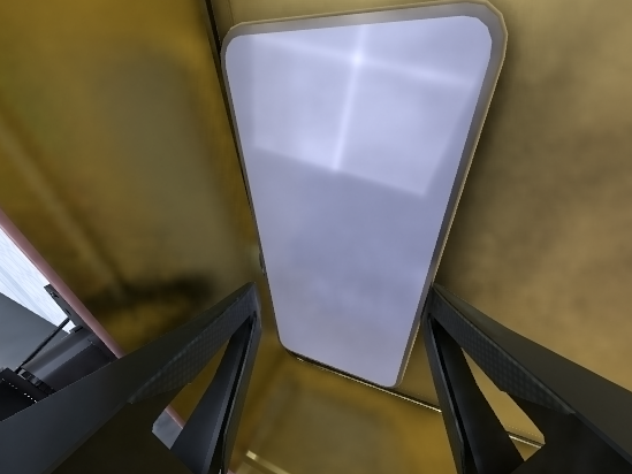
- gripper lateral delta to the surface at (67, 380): Left 31.1 cm
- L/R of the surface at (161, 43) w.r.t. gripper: Left
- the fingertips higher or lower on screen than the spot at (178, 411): Higher
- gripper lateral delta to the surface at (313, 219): Left 1.0 cm
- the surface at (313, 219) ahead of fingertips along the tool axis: 0.7 cm
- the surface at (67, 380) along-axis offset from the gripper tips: 6.6 cm
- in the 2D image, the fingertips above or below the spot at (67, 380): Above
